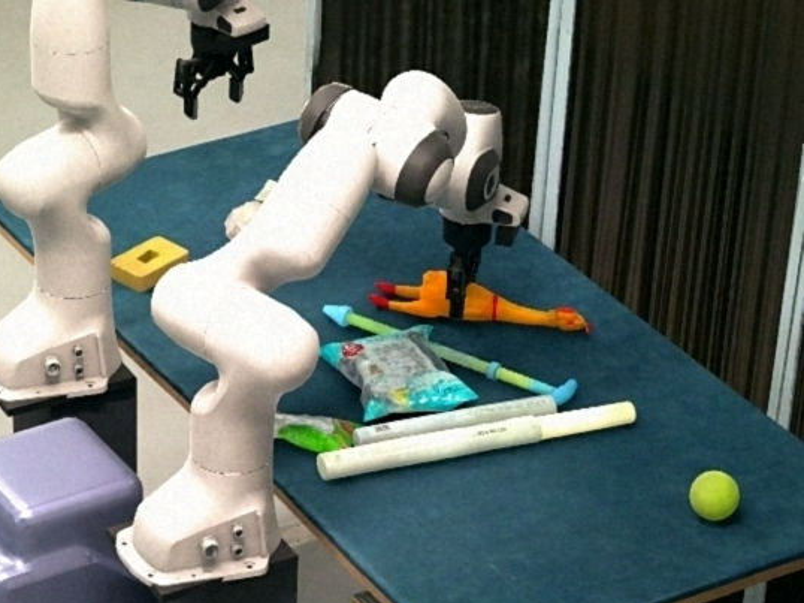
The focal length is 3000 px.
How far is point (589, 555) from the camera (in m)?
4.06
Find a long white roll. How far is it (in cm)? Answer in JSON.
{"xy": [507, 437], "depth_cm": 426.1}
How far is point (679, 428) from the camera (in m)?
4.34
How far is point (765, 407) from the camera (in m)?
4.66
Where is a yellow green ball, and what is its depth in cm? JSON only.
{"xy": [706, 500], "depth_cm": 410.7}
